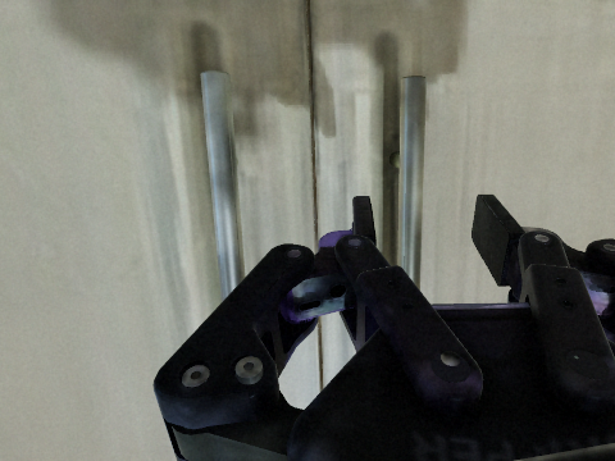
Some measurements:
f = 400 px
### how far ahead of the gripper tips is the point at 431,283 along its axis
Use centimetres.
4.4

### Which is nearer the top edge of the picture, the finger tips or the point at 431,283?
the finger tips

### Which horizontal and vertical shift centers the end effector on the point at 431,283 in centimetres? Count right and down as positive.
(1.9, 6.9)

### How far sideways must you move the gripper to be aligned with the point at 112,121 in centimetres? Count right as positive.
-14.3

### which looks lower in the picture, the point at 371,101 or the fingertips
the fingertips

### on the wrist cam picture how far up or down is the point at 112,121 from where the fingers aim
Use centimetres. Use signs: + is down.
-3.0

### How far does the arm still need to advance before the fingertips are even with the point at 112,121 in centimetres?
4.1

